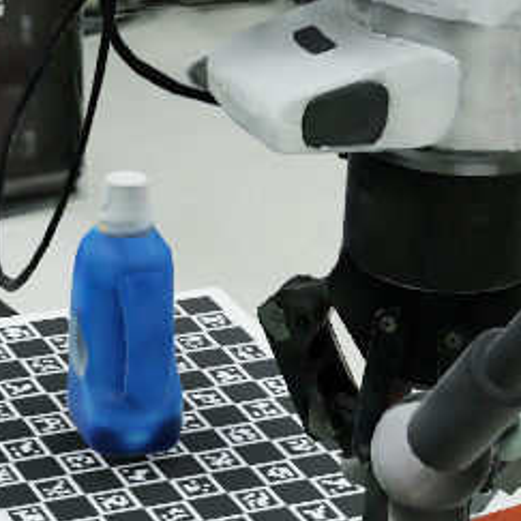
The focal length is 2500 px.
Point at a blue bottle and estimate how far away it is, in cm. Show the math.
Pixel: (106, 301)
Edges: (124, 237), (124, 456)
Size in pixels = 456 - 237 = 219 px
Actual size ≈ 10.1 cm
Depth = focal length * actual size / size in pixels = 2500 * 10.1 / 219 = 115.3 cm
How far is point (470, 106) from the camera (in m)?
0.850
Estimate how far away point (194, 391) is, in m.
1.221
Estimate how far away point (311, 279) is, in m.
0.965
